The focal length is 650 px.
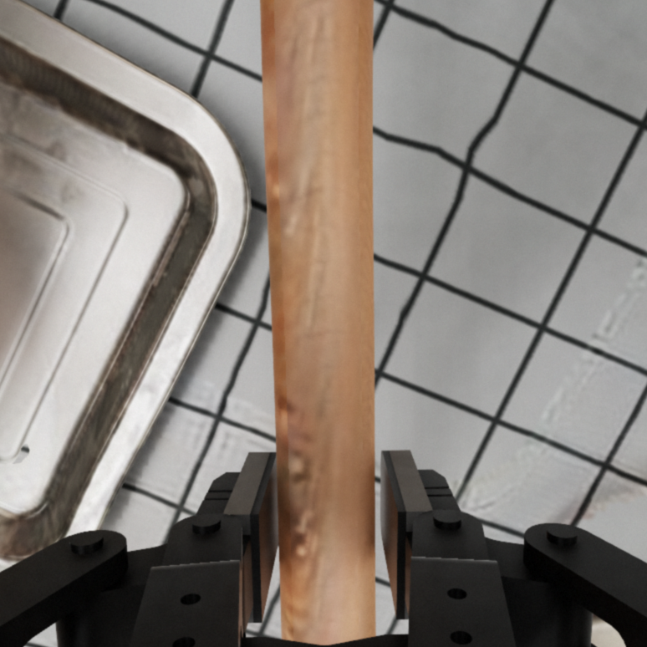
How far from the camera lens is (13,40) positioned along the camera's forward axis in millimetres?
200

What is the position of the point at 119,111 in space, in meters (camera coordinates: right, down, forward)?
(-0.063, -0.065, 0.207)

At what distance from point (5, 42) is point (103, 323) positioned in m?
0.091

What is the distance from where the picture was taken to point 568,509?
0.244 meters

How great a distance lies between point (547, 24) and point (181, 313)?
15.3 centimetres

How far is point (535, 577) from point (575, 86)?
17.4 centimetres

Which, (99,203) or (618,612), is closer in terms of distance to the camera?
(618,612)

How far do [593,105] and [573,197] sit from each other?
0.100ft

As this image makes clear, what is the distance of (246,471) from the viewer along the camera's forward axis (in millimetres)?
140

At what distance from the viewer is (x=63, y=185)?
224 mm

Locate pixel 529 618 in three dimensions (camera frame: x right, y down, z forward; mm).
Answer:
(33, 48, 102)

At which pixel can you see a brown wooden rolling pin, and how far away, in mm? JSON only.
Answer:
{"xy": [308, 78], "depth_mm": 122}

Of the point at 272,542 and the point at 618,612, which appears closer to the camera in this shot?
the point at 618,612

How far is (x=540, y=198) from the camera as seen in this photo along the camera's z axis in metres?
0.224

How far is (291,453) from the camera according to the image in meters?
0.133

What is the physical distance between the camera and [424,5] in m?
0.214

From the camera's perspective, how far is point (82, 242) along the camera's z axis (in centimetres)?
22.7

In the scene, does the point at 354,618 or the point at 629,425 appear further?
the point at 629,425
